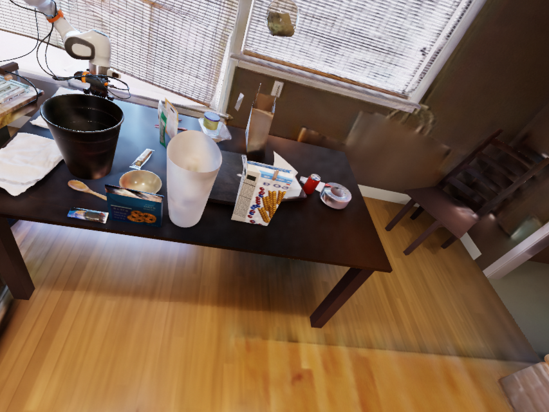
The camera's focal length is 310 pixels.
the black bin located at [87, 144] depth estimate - 1.11 meters
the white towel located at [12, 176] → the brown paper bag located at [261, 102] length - 1.24 meters
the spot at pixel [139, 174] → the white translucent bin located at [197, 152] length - 0.30 meters
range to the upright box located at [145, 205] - 1.11 meters
